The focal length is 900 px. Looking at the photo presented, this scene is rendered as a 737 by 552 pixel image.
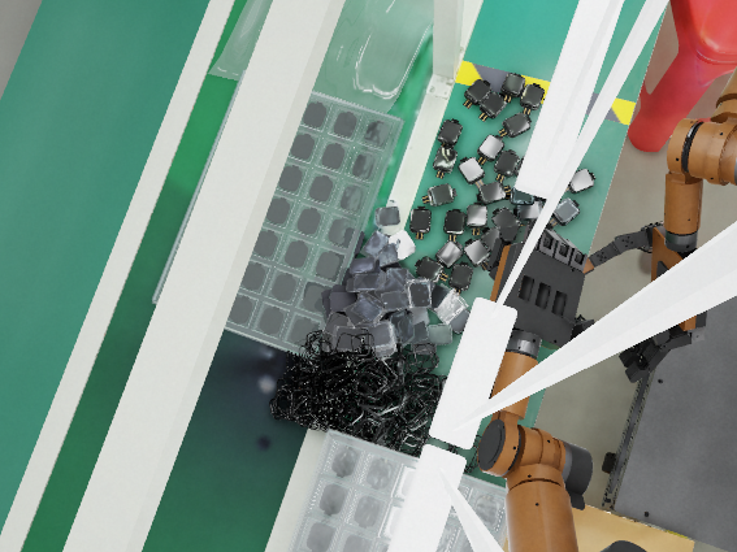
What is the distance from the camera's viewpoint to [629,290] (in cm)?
224.4

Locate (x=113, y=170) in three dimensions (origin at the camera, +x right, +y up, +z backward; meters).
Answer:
(-0.451, 0.187, -1.584)

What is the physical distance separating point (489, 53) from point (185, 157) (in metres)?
0.560

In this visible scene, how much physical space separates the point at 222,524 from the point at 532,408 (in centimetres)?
53.5

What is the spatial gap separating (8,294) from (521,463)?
3.034 ft

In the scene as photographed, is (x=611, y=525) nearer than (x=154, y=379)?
No

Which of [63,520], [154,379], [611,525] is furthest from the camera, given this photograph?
[611,525]

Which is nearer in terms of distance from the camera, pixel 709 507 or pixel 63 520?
pixel 63 520

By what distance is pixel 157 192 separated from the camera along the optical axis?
5.147ft

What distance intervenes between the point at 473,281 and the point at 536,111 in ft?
1.027

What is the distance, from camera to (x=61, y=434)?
1.501 meters

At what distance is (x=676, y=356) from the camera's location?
1.808 m

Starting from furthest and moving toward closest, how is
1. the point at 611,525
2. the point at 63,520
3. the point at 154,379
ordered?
1. the point at 611,525
2. the point at 63,520
3. the point at 154,379

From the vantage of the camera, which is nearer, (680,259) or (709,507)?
(680,259)

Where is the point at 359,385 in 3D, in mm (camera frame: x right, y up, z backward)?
(-15, -173, -1433)

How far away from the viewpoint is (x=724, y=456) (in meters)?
1.769

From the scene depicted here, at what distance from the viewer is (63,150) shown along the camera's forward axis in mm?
1597

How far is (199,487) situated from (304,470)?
0.178 m

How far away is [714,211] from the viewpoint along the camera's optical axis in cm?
226.7

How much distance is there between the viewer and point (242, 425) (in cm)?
149.1

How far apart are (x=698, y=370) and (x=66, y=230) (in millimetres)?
1226

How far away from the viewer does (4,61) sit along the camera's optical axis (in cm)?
246.4

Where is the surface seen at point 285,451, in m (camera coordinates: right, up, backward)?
(-0.137, -0.288, -1.479)
